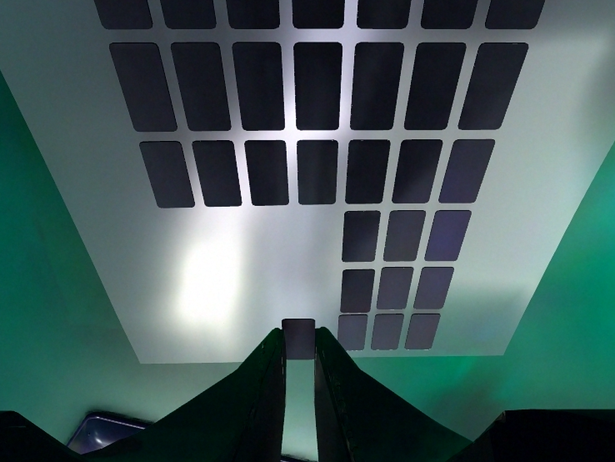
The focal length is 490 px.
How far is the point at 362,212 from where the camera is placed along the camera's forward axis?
0.113 metres

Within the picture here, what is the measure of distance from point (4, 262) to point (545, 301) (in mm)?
147

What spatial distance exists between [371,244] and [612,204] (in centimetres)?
5.8

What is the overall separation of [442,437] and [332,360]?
0.037 meters

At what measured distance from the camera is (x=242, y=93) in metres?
0.091

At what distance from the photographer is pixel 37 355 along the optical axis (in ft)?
0.510

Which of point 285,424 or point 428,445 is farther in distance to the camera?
point 285,424

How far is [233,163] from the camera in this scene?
0.335 ft

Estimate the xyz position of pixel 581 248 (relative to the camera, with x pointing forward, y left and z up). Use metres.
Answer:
(0.126, -0.070, -0.005)

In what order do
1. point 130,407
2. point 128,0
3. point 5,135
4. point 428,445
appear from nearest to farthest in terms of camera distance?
1. point 428,445
2. point 128,0
3. point 5,135
4. point 130,407

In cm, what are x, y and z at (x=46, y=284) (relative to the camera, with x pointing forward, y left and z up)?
(13.2, 7.0, -1.4)

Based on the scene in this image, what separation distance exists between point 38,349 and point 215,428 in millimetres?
117

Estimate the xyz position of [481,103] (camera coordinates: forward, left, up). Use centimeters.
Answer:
(9.2, -3.3, 2.4)

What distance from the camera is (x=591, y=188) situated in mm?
112

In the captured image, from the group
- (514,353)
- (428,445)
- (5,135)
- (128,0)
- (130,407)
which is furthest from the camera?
(130,407)

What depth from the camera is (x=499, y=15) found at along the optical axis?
79 mm

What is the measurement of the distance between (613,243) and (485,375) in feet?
0.217

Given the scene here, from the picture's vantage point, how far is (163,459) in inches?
1.94

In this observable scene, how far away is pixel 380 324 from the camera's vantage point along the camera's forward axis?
0.472 ft

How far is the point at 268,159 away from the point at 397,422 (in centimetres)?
5.9

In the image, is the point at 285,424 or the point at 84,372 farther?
the point at 285,424

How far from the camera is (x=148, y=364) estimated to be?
16.0 centimetres

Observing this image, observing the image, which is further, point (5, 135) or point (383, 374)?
point (383, 374)
